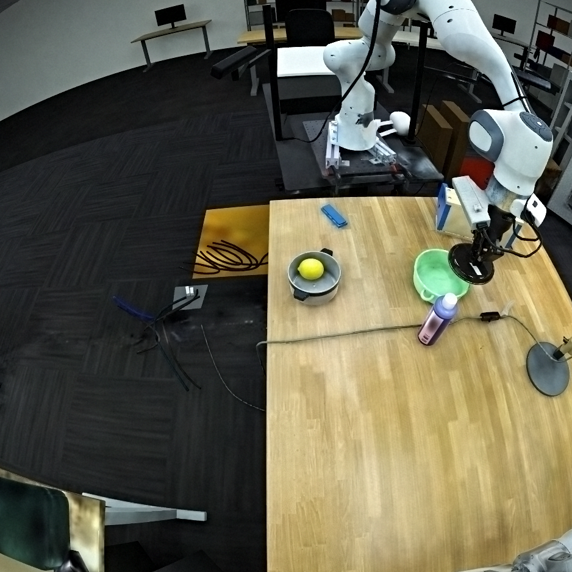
1. Ranking the black pot lid at pixel (457, 258) and the white rounded capsule at pixel (401, 119) by distance from the camera, which comes out farther?
the white rounded capsule
2. Estimate how far the white rounded capsule at pixel (401, 119) lies from the black pot lid at pixel (457, 258) in the physical scene. I need it in inches.
around 32.2 in
3. Tell me the distance from the camera to the yellow lemon at pixel (317, 268). I need it in inches.
around 30.4 in
4. From where this photo was taken, how far away is the spot at (396, 541), in inches?
around 17.6 in
5. distance from camera to the spot at (328, 239), in inches?
around 35.1 in
